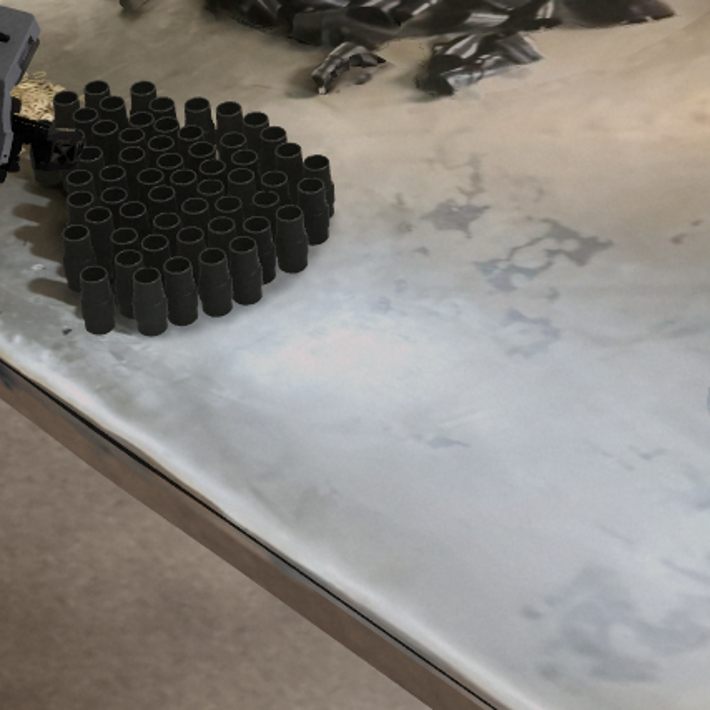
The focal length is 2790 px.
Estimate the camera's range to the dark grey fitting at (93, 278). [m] 2.08 metres
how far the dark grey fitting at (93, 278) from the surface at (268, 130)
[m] 0.21 metres
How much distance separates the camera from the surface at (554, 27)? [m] 2.36 metres
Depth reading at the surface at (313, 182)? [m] 2.15 metres
